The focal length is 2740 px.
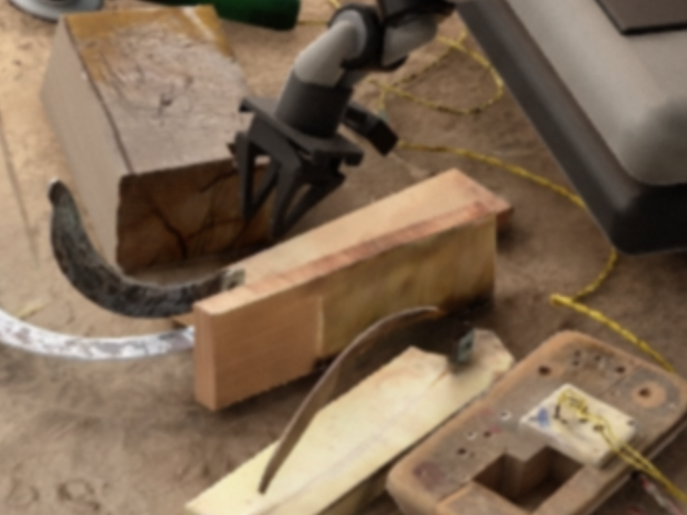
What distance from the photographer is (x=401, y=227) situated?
2.531m

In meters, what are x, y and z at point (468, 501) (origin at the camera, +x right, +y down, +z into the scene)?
(0.100, 0.195, 2.199)

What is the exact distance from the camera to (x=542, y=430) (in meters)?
2.264

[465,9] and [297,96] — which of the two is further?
[465,9]

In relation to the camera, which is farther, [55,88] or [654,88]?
[55,88]

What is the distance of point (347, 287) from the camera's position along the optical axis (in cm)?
236.7

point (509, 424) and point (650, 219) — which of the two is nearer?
point (509, 424)

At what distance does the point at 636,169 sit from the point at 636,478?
31.8cm

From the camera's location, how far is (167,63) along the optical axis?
2590mm

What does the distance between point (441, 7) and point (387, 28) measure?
0.053 metres

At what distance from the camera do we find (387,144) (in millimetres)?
2422

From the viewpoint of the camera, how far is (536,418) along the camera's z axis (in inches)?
89.66

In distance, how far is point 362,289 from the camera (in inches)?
93.65

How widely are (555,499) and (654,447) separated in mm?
123

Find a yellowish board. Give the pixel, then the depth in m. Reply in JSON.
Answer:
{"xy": [337, 443], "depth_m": 2.270}

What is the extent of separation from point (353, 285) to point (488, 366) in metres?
0.136

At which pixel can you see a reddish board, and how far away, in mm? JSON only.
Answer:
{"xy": [272, 312], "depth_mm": 2325}

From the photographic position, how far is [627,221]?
2455 mm

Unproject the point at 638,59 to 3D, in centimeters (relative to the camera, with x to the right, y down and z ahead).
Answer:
(26.7, -18.0, 247.8)
